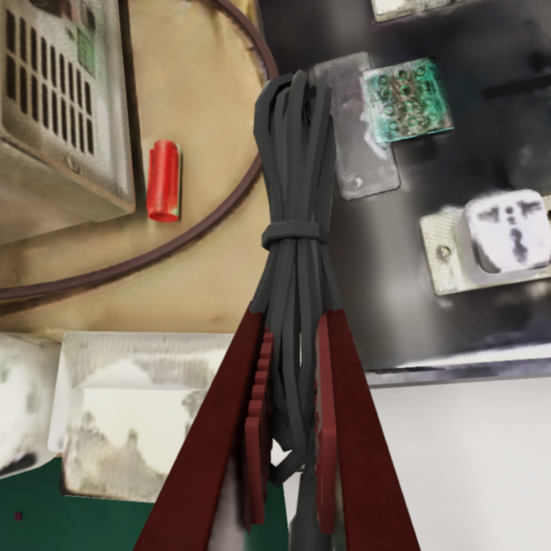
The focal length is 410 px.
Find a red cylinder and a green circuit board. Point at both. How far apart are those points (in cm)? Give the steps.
Red cylinder: pixel (164, 198), depth ≈ 24.5 cm
Green circuit board: pixel (411, 112), depth ≈ 25.5 cm
Gap across the image ≈ 16.2 cm
Depth gap = 25.5 - 24.5 = 1.0 cm
Straight-line distance = √(gap across the image² + depth gap²) = √(16.2² + 1.0²) = 16.2 cm
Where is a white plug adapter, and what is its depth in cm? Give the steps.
Location: (496, 236)
Edges: (497, 194), (514, 280)
Size in pixels = √((514 - 497)² + (280 - 194)²) = 88 px
Actual size ≈ 4.6 cm
Distance = focal length × actual size / size in pixels = 410 × 4.6 / 88 = 21.4 cm
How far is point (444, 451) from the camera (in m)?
0.28
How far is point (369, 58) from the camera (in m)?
0.27
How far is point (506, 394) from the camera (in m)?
0.28
